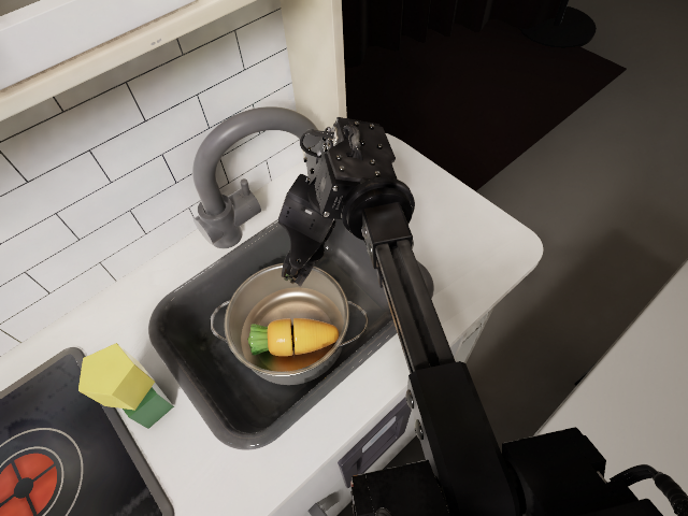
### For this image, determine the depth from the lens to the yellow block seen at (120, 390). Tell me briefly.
I'd say 331 mm.

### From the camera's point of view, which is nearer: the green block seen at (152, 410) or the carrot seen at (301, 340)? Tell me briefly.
Going with the green block.

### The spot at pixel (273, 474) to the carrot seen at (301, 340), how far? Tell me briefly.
roughly 127 mm

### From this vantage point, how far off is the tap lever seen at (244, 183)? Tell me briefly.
The depth is 451 mm.

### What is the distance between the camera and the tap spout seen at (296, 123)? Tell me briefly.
Somewhere near 401 mm.

